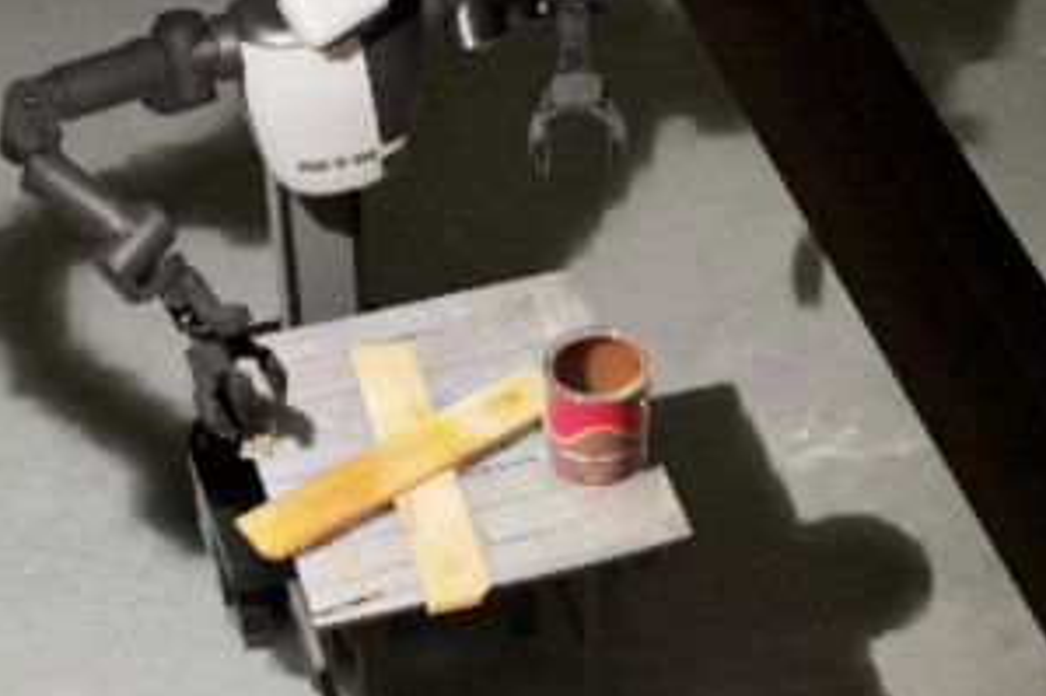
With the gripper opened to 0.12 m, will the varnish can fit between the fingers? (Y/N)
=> N
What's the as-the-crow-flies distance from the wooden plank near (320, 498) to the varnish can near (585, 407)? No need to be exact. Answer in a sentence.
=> I'd say 0.4 m.
